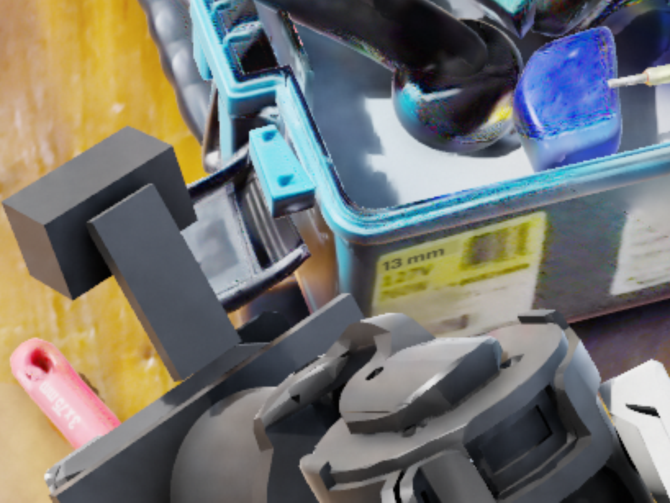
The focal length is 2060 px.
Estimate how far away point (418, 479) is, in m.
0.414
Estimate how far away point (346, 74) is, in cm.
71.8
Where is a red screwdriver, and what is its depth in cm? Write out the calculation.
Location: (45, 359)
Endpoints: (40, 409), (78, 377)
Span in the image = √((78 - 40)² + (409 - 377)²) = 50 px
Physical span ≈ 1.6 cm
Distance from the camera = focal length × physical span / span in the image = 2060 × 1.6 / 50 = 65.9 cm
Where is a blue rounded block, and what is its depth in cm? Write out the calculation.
Location: (575, 108)
Endpoints: (511, 113), (617, 88)
Span in the image = √((617 - 511)² + (113 - 88)²) = 109 px
Physical span ≈ 3.6 cm
Distance from the camera = focal length × physical span / span in the image = 2060 × 3.6 / 109 = 68.0 cm
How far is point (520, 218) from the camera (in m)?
0.641
